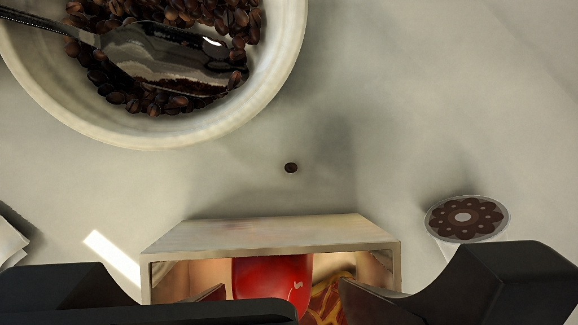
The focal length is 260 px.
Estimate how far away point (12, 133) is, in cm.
17.4
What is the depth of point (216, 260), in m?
0.183
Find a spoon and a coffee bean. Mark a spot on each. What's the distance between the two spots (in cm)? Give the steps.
Spoon: at (155, 60), depth ≈ 16.0 cm
Coffee bean: at (114, 20), depth ≈ 15.2 cm
Gap across the image ≈ 2.9 cm
Depth gap = 16.0 - 15.2 = 0.8 cm
Total distance = √(gap across the image² + depth gap²) = √(2.9² + 0.8²) = 3.0 cm
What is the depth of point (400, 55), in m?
0.195
